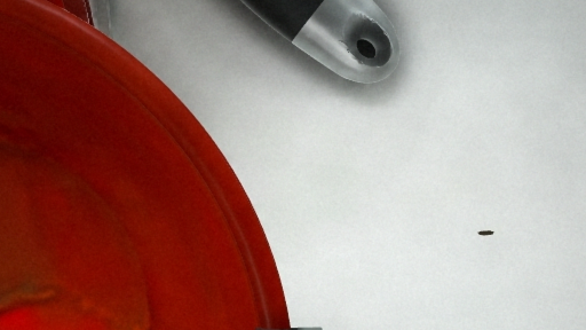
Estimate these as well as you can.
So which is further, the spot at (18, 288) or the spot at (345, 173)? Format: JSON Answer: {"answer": "spot at (345, 173)"}
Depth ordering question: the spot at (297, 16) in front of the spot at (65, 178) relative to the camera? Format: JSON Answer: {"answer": false}
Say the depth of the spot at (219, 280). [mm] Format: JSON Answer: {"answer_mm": 198}
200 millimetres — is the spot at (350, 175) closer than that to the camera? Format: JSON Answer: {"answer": false}
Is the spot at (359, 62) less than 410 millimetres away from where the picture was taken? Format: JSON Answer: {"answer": true}
